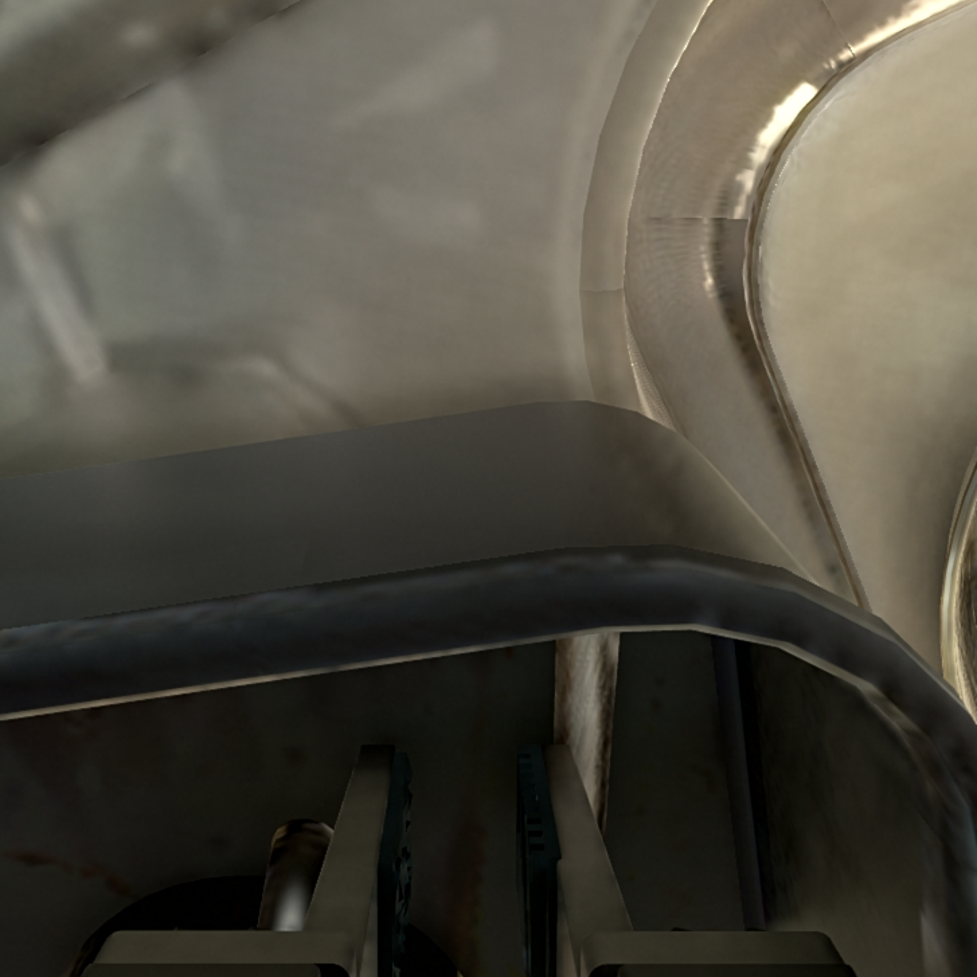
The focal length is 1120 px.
- How far do I need to slide sideways to line up with the point at (206,727)? No need to be exact.
- left: 5 cm
- How far do I need to slide sideways to line up with the point at (731,876)? No need to be exact.
- right: 5 cm
- left or right to line up w/ the point at (538,737)?
- right
